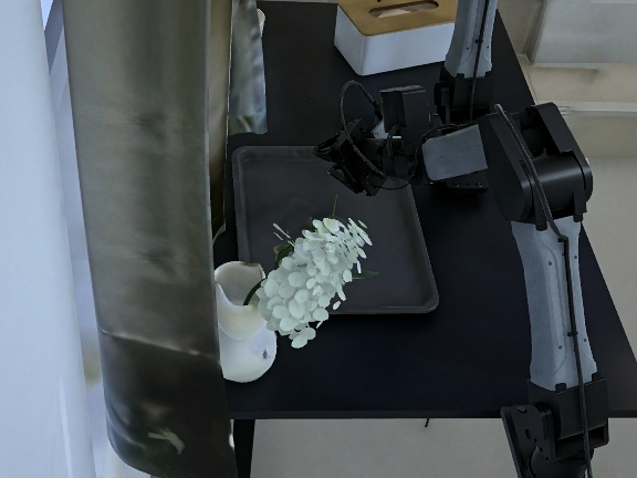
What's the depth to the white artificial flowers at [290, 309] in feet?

3.7 feet

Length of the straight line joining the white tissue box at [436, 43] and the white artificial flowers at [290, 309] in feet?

3.0 feet

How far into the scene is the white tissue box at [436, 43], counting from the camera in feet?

6.1 feet

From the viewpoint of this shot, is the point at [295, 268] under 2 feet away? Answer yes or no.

no

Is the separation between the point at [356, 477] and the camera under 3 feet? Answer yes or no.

no

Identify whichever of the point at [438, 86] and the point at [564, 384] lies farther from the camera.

the point at [438, 86]

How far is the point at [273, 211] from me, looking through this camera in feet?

5.1 feet

